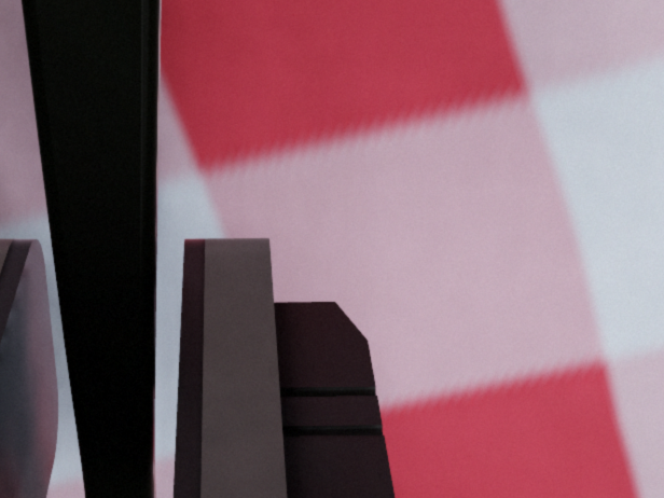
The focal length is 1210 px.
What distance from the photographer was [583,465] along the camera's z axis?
175mm

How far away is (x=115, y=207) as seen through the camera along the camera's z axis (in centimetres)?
8.7

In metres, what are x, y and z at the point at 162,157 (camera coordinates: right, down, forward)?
(-0.020, -0.011, 0.145)

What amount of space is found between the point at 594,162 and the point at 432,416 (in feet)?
0.141

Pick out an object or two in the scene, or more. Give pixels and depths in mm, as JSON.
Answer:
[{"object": "dark spoon", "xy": [102, 151], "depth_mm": 85}]

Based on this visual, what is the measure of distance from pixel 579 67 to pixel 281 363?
0.229ft

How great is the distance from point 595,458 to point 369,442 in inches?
4.00

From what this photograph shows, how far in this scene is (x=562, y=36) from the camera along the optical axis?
0.140 meters

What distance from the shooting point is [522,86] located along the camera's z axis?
0.469 feet

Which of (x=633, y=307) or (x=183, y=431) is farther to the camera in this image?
(x=633, y=307)

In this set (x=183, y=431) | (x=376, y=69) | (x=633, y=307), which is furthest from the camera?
(x=633, y=307)

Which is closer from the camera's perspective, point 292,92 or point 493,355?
point 292,92

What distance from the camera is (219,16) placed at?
0.136 m

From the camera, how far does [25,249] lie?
9.1 cm

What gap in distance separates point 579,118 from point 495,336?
0.107 feet

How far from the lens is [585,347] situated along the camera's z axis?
164 millimetres

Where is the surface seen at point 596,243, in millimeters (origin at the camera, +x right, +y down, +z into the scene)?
(33, -1, 155)

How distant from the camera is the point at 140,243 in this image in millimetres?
89
